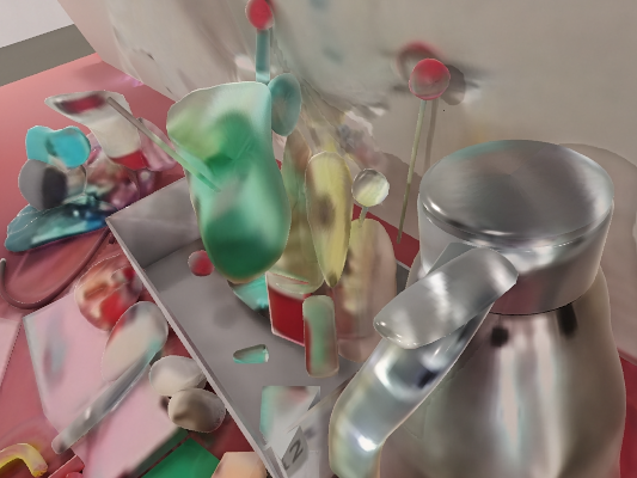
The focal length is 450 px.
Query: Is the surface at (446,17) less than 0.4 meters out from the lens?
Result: Yes.
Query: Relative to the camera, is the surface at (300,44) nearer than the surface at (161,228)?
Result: Yes.
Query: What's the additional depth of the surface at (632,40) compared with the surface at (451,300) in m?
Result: 0.083
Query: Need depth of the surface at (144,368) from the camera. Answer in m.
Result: 0.441
